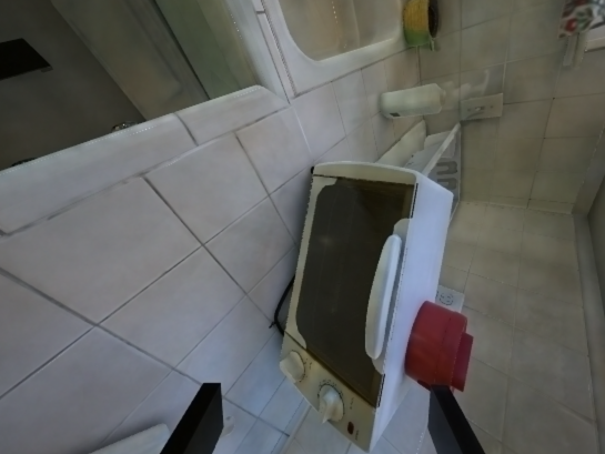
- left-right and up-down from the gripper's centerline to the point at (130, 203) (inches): 7.9 left and 2.4 up
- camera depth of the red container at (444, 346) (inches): 11.3
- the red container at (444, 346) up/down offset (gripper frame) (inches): 5.7 down
